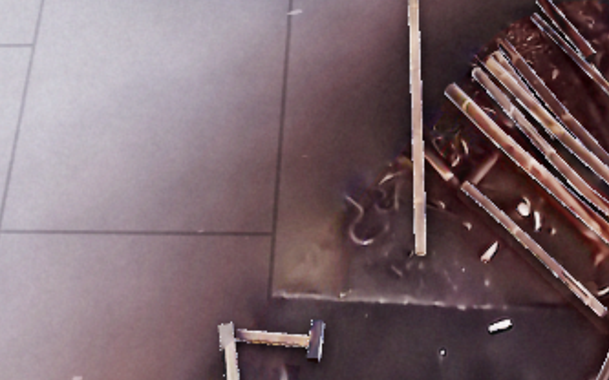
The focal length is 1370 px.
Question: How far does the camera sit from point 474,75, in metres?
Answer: 2.76m or so.

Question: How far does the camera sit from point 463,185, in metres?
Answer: 2.63m or so.

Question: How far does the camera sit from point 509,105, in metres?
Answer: 2.69m or so.

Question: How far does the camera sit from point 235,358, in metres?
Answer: 2.51m or so.

